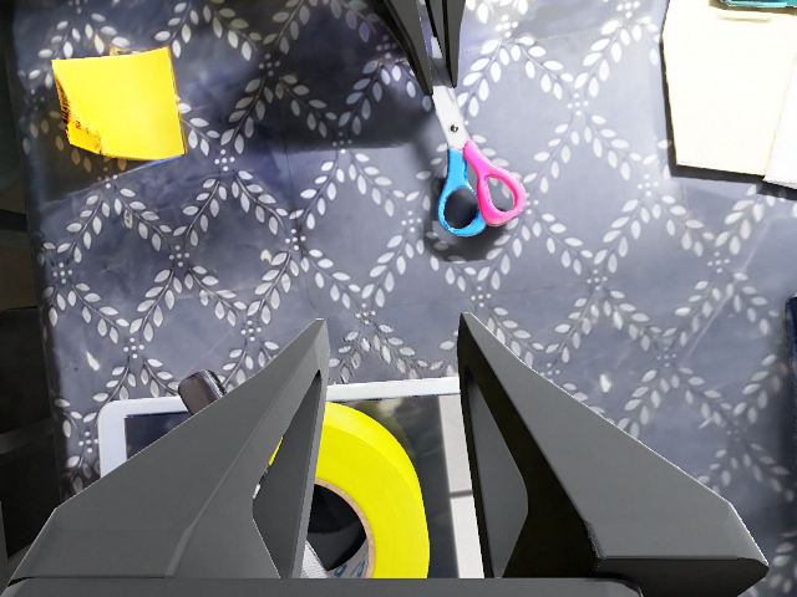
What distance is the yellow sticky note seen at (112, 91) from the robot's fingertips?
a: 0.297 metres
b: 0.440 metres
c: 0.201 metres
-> a
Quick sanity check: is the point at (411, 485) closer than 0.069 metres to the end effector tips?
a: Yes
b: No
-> b
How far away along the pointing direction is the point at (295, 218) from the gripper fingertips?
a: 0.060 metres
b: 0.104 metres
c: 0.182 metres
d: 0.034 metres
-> c
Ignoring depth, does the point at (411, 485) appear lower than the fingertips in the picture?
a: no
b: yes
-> b
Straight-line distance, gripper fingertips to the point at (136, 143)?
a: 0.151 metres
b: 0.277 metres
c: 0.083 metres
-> b
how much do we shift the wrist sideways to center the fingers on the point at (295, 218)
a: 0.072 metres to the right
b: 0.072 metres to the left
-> b
